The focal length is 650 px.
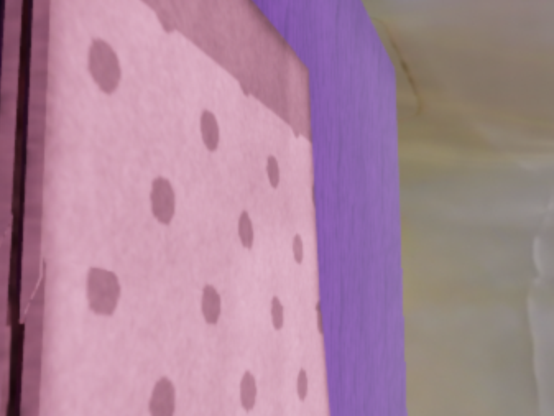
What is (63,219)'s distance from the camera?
0.286 feet

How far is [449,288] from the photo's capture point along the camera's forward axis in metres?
0.709

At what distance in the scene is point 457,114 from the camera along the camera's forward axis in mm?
518

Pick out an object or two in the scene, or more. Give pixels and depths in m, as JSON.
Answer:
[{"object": "short trousers", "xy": [129, 263], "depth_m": 0.101}]

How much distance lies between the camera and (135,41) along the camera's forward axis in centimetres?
10.9

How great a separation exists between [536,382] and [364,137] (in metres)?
0.453

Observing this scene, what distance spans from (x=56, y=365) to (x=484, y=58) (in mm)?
392

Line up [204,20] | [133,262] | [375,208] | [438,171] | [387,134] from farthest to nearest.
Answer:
[438,171] > [387,134] > [375,208] > [204,20] > [133,262]

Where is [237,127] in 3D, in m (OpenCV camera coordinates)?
(-0.009, -0.018, 0.146)

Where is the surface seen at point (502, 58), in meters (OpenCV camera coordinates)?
(0.137, -0.091, 0.418)

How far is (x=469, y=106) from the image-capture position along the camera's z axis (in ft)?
1.632

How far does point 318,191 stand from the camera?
0.757ft

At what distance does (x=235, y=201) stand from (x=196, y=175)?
18mm

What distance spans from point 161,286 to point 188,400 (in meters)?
0.022

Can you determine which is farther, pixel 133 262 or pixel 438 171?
pixel 438 171

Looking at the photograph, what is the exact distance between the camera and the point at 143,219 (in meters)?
0.106

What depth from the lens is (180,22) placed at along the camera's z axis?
0.409 feet
